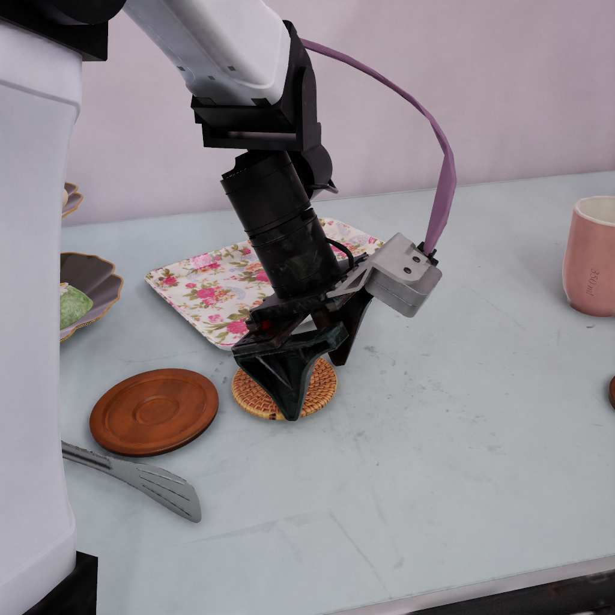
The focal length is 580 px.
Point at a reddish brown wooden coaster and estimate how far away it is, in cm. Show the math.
Position in the image: (174, 403)
Edge pixels: (90, 432), (217, 393)
Apparent size = sqrt((217 - 90)^2 + (432 - 393)^2) = 133 px
Physical size ≈ 11.3 cm
Depth = focal length * physical size / apparent size = 580 * 11.3 / 133 = 49.3 cm
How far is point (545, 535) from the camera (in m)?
0.403
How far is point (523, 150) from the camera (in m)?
1.010
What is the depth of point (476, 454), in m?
0.471
